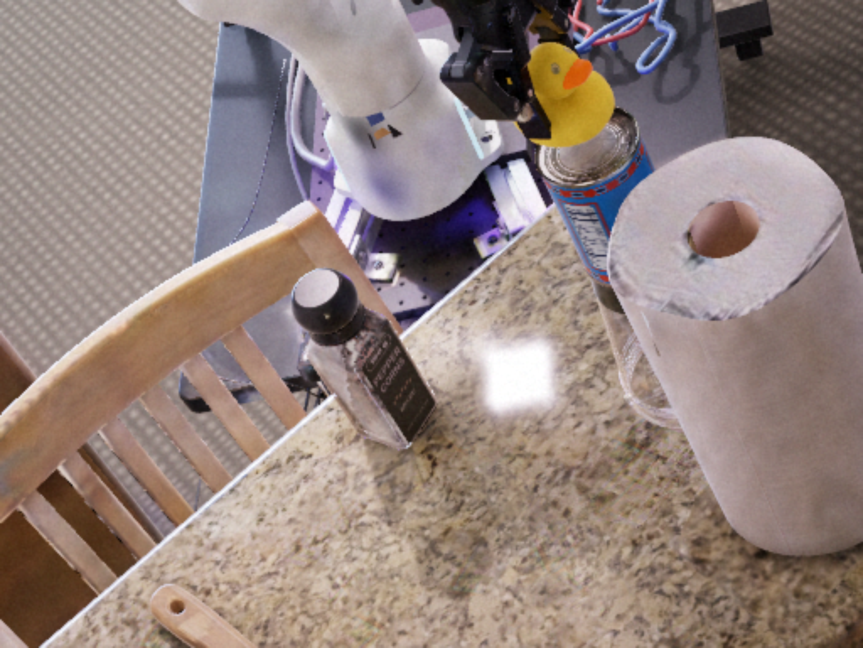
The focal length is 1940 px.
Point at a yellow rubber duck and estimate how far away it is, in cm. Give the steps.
Location: (582, 100)
Endpoints: (569, 49), (574, 144)
Apparent span = √((574 - 569)² + (144 - 49)²) = 95 px
Real span ≈ 6.4 cm
Depth = focal length × real span / apparent span = 1940 × 6.4 / 95 = 130.7 cm
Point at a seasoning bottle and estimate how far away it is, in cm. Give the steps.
Location: (380, 375)
Endpoints: (339, 405), (412, 360)
Apparent span = √((412 - 339)² + (405 - 360)²) = 86 px
Real span ≈ 7.1 cm
Depth = focal length × real span / apparent span = 1940 × 7.1 / 86 = 160.2 cm
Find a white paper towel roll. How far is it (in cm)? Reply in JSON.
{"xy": [735, 331], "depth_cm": 117.9}
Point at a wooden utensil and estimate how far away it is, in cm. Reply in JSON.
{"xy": [213, 630], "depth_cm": 150.4}
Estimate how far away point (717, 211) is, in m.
1.238
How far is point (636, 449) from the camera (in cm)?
148.8
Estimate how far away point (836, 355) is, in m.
1.223
